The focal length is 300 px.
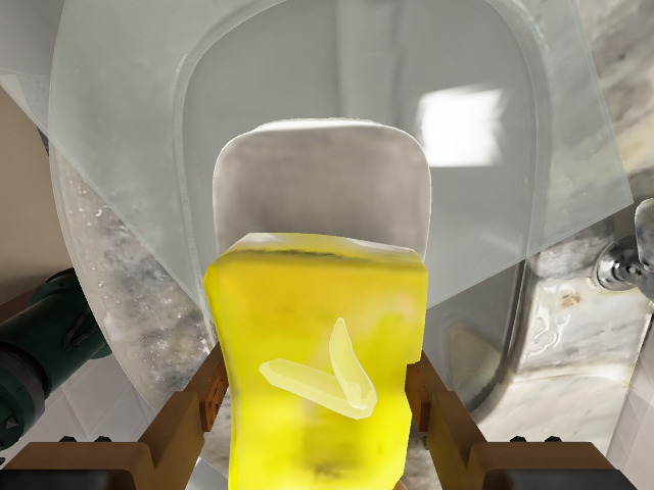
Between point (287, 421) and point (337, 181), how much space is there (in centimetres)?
11.0

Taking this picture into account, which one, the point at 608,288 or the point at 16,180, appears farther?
the point at 16,180

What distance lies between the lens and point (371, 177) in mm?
153

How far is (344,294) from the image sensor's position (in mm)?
98

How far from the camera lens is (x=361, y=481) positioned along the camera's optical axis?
0.123 m

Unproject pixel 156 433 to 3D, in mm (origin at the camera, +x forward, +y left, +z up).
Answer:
(77, 44, -49)

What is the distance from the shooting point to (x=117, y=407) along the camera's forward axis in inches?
46.47

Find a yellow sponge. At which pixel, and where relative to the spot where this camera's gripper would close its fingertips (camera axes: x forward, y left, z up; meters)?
(296,322), offset (-0.026, 0.006, 0.018)

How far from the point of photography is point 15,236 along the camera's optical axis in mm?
1129

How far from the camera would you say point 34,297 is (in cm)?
42.1

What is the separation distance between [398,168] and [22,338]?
43.8 centimetres

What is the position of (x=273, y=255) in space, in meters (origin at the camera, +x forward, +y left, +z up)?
(0.094, 0.017, -0.003)

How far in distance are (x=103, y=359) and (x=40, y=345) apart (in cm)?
101.4

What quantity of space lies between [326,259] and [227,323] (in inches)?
1.59

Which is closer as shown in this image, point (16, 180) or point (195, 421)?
point (195, 421)

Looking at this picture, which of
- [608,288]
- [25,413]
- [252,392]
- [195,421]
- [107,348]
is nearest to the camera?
[195,421]

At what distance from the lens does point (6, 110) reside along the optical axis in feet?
3.224

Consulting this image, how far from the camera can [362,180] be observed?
0.153 m
